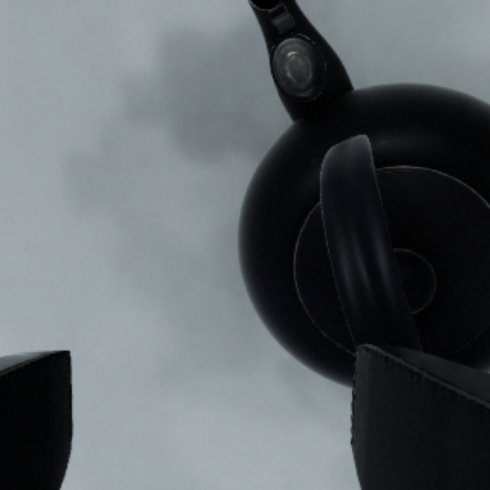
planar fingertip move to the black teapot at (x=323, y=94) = 0.04 m to the right, 0.08 m up
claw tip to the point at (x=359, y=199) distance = 0.06 m
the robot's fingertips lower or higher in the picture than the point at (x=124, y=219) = lower
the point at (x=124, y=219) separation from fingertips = 0.22 m
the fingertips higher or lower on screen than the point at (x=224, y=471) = higher
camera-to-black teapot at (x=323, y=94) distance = 0.18 m
